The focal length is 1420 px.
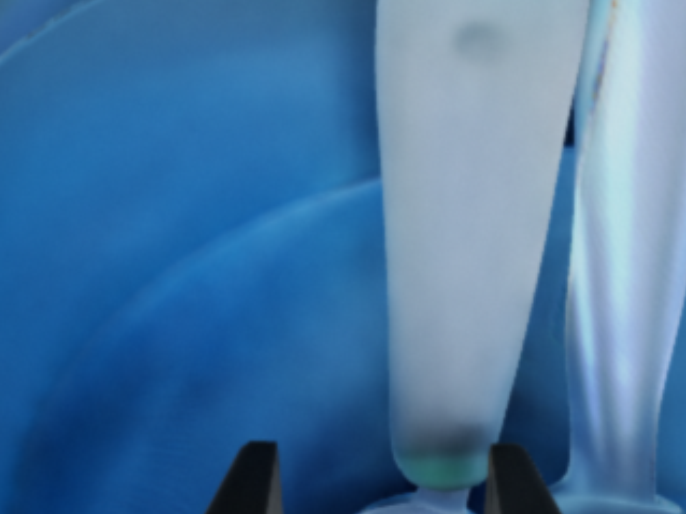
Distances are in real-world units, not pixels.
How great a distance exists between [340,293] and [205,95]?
55mm

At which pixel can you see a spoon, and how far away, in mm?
(484, 82), 96 mm

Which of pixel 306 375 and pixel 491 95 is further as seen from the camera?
pixel 306 375

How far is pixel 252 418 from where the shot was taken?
0.585 feet

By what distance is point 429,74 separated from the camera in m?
0.097

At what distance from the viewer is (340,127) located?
0.379 feet

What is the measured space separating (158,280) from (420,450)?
3.1cm

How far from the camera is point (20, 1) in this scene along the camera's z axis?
151mm

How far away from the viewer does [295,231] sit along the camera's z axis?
14.5 centimetres

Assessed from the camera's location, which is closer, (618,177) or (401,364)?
(618,177)

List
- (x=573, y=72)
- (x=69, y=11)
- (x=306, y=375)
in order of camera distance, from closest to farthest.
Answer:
1. (x=573, y=72)
2. (x=69, y=11)
3. (x=306, y=375)

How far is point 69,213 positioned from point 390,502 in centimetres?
6.4

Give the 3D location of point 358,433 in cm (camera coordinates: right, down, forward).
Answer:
(0.2, 2.3, 18.8)

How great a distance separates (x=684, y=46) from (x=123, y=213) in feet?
0.173

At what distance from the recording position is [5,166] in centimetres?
12.8

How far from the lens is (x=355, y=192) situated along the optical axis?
0.138 metres

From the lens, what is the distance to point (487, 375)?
12.9 cm

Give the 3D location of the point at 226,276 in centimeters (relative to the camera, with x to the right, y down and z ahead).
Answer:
(-1.2, 0.2, 14.7)
